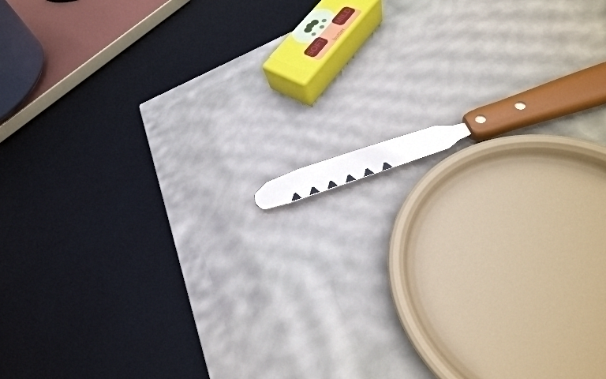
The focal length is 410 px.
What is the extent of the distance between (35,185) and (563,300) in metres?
0.296

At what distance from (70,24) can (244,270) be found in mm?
262

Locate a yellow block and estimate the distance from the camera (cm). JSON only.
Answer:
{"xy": [309, 41], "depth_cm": 24.1}

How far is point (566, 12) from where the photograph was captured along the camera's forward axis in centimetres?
23.8

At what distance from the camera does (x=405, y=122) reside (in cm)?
22.5

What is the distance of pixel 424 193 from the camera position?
188mm

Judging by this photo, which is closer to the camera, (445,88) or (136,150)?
(445,88)

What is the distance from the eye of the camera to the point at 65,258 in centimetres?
23.3

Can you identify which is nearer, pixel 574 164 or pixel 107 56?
pixel 574 164

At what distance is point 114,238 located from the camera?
0.232 metres

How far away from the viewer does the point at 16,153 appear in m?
0.284

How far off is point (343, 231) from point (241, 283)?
0.055 metres

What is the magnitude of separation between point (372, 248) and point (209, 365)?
91mm

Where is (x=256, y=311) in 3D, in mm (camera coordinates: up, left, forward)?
(-57, 22, 192)

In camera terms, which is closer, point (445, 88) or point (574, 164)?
point (574, 164)

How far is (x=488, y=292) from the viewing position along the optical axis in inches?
6.67

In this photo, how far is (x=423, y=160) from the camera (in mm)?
211

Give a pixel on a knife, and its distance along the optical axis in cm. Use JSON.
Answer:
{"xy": [308, 178], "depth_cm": 21.4}

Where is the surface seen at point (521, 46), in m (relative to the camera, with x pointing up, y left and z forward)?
(0.080, -0.123, 0.233)
